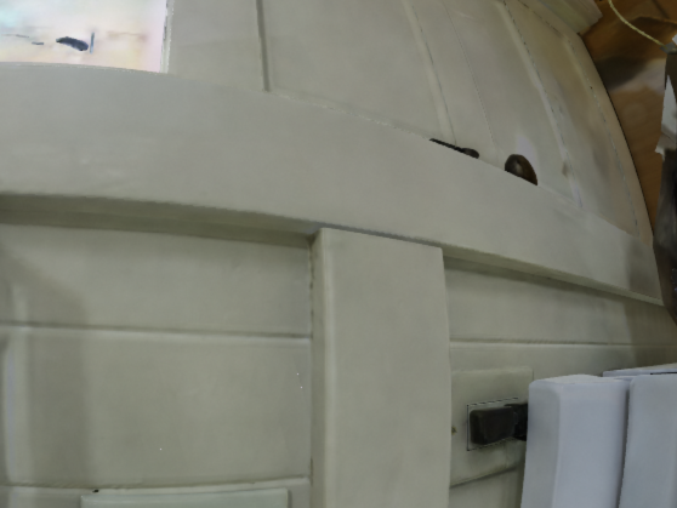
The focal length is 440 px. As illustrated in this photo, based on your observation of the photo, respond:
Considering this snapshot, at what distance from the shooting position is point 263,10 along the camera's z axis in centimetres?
48.4

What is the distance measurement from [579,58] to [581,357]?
109.8cm

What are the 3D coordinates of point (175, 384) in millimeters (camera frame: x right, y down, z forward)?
(-83, 67, 205)

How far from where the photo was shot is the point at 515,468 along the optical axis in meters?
0.330

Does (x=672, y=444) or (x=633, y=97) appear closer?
(x=672, y=444)

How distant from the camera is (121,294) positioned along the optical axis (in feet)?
0.669

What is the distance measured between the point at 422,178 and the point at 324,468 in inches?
8.24

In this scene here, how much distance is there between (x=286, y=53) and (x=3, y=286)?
412 mm

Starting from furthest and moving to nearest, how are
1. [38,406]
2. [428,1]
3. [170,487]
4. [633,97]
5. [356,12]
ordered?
[633,97] → [428,1] → [356,12] → [170,487] → [38,406]

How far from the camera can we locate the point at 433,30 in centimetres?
66.0

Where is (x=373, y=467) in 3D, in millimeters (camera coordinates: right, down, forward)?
(25, 122, 233)

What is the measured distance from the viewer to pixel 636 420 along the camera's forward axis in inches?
10.80

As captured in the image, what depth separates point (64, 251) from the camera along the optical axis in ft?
0.635

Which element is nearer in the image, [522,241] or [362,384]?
[362,384]

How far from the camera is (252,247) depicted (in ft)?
0.826

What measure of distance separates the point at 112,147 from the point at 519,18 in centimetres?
108.0

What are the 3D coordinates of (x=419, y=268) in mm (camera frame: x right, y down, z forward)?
(55, 9, 292)

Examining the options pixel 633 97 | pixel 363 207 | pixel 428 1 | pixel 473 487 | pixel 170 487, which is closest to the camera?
pixel 170 487

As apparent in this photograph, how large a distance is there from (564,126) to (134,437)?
95.8cm

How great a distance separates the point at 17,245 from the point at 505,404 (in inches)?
14.05

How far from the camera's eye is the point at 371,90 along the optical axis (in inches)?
20.97

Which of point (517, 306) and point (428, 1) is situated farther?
point (428, 1)

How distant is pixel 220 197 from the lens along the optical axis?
0.745 feet
